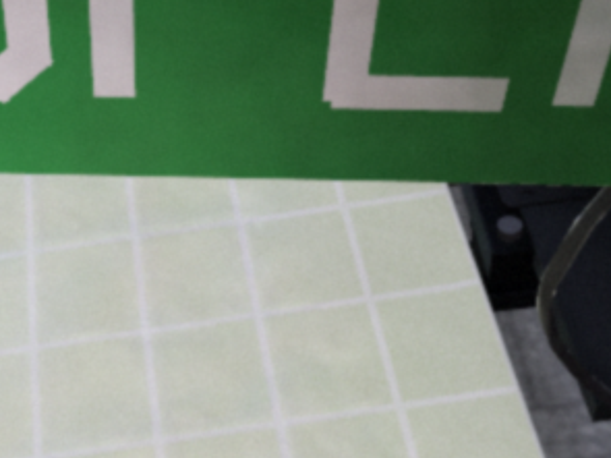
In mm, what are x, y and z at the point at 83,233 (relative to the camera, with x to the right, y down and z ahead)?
(-83, 1, 475)

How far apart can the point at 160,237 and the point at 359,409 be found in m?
0.107

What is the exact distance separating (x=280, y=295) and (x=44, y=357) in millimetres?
85

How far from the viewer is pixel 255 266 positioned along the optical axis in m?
0.460

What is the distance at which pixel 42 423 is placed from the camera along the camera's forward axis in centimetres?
41.2

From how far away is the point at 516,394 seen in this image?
1.367 ft

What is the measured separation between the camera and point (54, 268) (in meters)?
0.462

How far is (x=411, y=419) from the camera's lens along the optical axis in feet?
1.347

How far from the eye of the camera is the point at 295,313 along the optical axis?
44.3 centimetres

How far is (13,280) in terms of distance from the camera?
458 mm

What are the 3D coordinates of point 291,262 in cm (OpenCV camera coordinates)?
(-0.5, 1.2, 46.1)

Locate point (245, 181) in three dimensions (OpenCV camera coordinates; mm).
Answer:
(-23, -18, 492)

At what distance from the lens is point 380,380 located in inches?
16.61

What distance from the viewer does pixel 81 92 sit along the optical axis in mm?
95

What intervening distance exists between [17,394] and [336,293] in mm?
116
